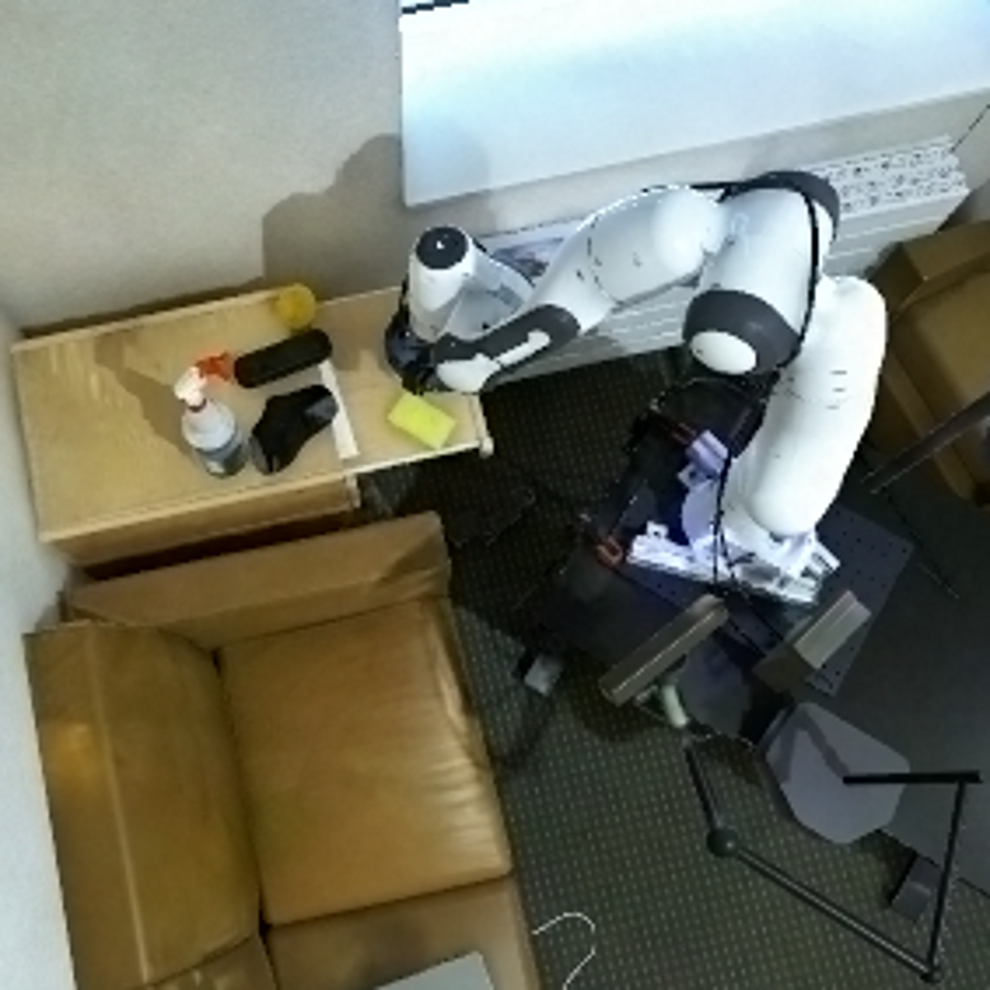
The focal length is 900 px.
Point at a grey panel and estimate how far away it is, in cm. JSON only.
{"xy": [830, 809], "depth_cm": 141.2}
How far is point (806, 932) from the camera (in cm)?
217.1
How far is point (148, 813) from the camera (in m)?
1.444
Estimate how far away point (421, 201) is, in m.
1.676
